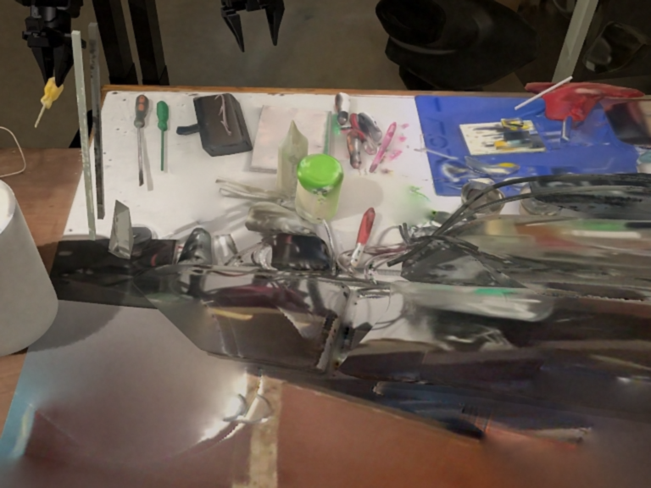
<question>In this picture, how far from the camera is the circuit board @ <525, 139>? I need it in m.</question>
<answer>1.320 metres</answer>
<question>Camera distance of the white squeeze bottle @ <286, 161>? I need it in m.</question>
<answer>1.152 metres</answer>
<question>Along the viewing direction, how far away is the jar @ <319, 190>? I need it in m.</question>
<answer>1.107 metres</answer>
